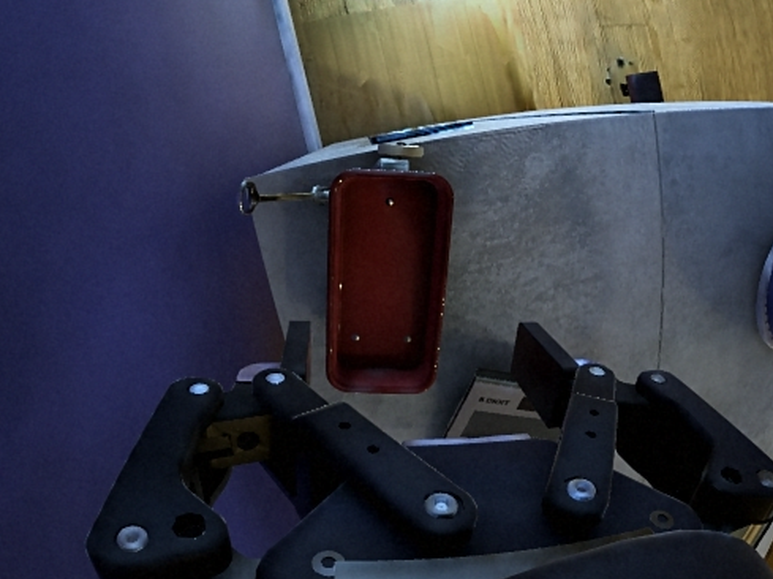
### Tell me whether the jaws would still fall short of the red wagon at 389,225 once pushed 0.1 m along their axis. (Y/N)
N

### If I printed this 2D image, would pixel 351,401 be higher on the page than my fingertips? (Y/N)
N

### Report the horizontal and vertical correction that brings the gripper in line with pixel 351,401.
left 0.02 m, down 0.07 m

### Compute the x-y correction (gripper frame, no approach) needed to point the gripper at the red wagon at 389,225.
left 0.00 m, up 0.03 m

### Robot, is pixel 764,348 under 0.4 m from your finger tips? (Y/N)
Y

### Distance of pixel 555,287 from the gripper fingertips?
0.11 m

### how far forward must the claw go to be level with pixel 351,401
0.07 m

